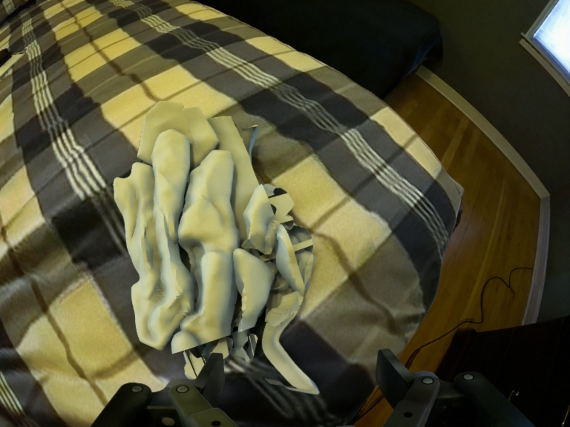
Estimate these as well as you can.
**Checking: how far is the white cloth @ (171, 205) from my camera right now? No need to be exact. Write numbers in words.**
Twenty-two centimetres.

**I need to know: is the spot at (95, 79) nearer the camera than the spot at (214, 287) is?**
No.

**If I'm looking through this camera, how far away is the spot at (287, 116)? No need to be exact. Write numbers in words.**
Thirty-eight centimetres.

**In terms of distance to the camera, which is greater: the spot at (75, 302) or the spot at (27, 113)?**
The spot at (27, 113).

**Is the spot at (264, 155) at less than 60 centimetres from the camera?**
Yes.

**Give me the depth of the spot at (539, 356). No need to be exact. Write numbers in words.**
Forty-three centimetres.

